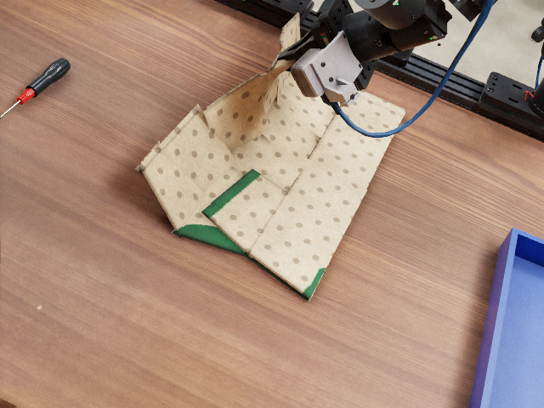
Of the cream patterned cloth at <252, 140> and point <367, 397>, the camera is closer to point <367, 397>.
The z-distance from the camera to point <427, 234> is 1005 millimetres.
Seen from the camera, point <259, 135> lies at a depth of 1023 millimetres.
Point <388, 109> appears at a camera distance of 1151 millimetres.
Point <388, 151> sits 1100 millimetres from the camera.
